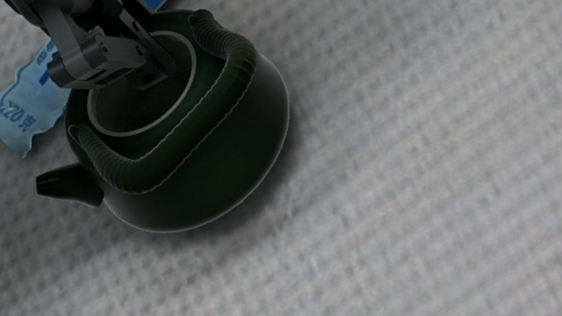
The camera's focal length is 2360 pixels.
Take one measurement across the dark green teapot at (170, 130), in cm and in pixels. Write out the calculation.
Actual span ≈ 10.2 cm
Edge pixels: (132, 226), (215, 20)
Span in pixels = sqrt((215 - 132)^2 + (226 - 20)^2) = 222 px
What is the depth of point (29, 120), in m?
1.151
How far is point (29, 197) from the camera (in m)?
1.129
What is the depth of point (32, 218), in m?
1.120
